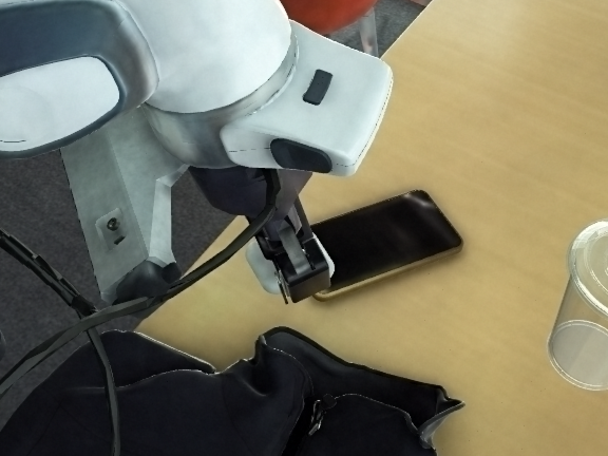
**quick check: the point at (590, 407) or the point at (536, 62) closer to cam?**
the point at (590, 407)

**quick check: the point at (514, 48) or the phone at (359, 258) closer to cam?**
the phone at (359, 258)

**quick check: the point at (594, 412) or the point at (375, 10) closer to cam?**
the point at (594, 412)

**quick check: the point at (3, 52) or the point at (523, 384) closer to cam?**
the point at (3, 52)

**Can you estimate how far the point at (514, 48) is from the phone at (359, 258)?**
362 mm

